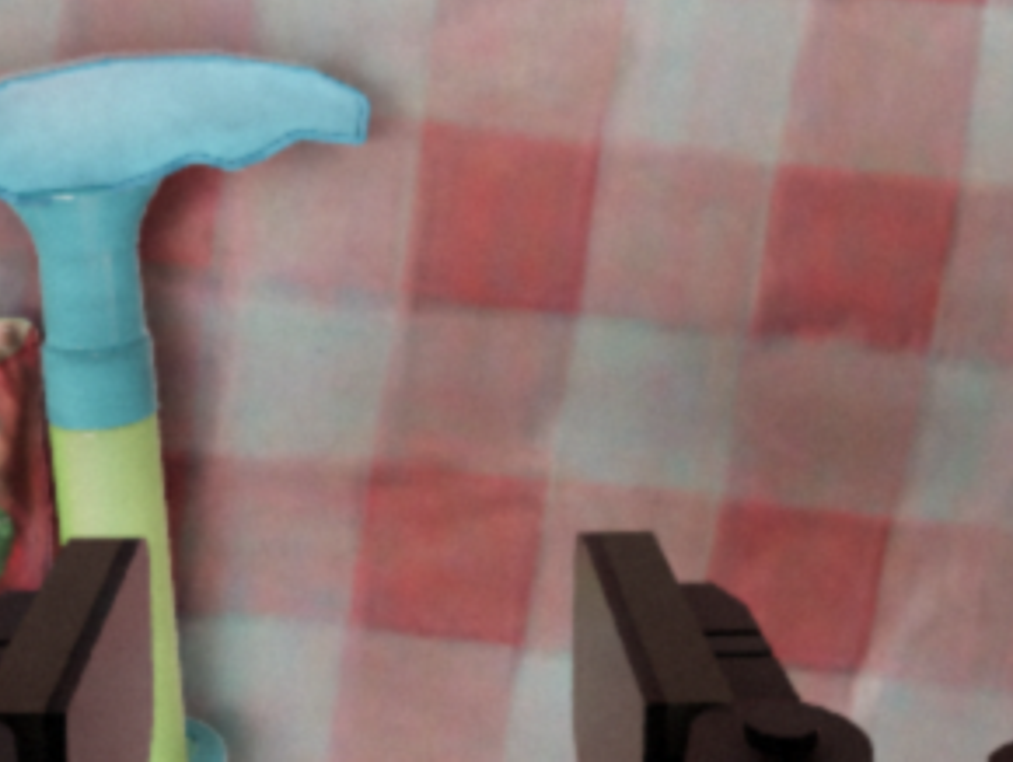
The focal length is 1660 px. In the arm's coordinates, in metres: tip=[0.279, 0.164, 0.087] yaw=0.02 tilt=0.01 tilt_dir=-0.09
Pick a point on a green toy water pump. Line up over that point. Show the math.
Green toy water pump: pixel (113, 145)
Spot straight below the gripper: (365, 309)
Gap right in the picture ≈ -0.038 m
Gap up in the picture ≈ 0.031 m
Picture right, in the arm's axes = (cos(yaw), sin(yaw)) = (cos(0.02), sin(0.02)) = (1.000, 0.020)
Picture up, in the arm's axes = (-sin(yaw), cos(yaw)) = (-0.020, 1.000)
Move = gap right × picture right + gap up × picture up = -0.038 × (1.000, 0.020) + 0.031 × (-0.020, 1.000) = (-0.039, 0.030) m
New position = tip + move = (0.279, 0.164) + (-0.039, 0.030) = (0.240, 0.194) m
Length of the move = √((-0.039)² + 0.030²) = 0.049 m
Lined up before the move (within 0.02 m)? 0.049 ≥ 0.02, so no
